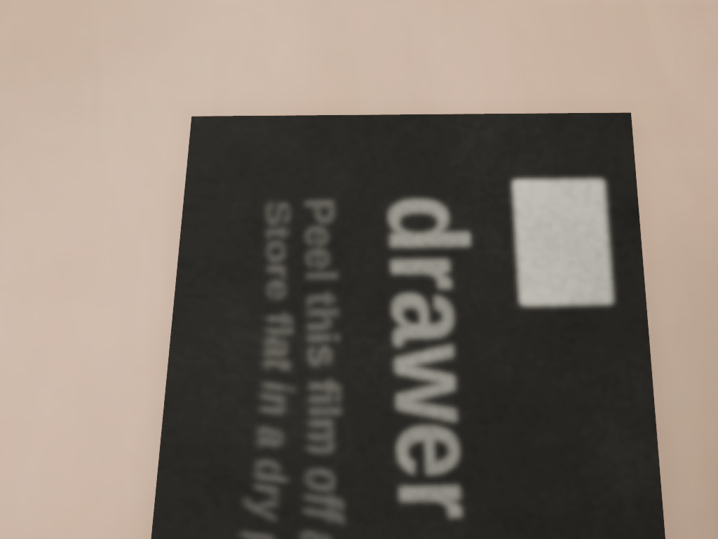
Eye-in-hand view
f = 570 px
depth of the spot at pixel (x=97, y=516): 113 mm.
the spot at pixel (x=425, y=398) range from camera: 66 mm.
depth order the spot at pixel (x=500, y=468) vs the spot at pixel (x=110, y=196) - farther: The spot at pixel (x=110, y=196).
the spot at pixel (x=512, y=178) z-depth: 69 mm.
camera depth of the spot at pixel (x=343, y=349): 66 mm.
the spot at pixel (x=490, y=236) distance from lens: 68 mm.
